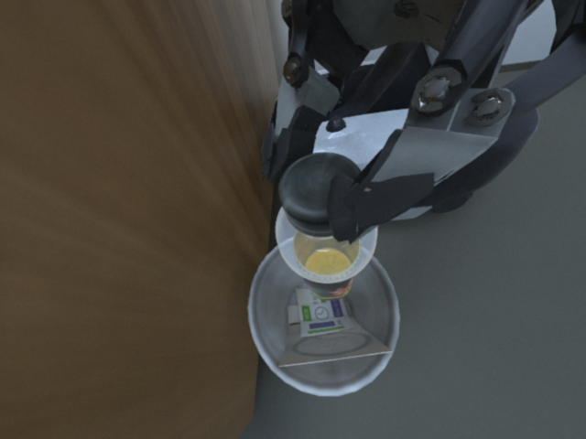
Camera-wise, the white printed paper leaflet seen at (316, 317) or the surface at (408, 136), which is closer?
=> surface at (408, 136)
Depth estimate for the surface at (402, 97), please. Use mm. Just the number.
=> 497
distance camera the surface at (265, 328)
Use mm. Just the number.
=> 360
Say how far the white printed paper leaflet seen at (316, 317) is from the surface at (265, 328). Use mm. Just the number.
=> 218
Find the distance between the surface at (382, 144) and the camera. Use mm. Just the number.
=> 421
Is it the surface at (394, 329) or the surface at (288, 171) that's farther from the camera?
=> surface at (394, 329)
What's the camera depth reading for the surface at (360, 106) in mm? Just the number.
=> 608
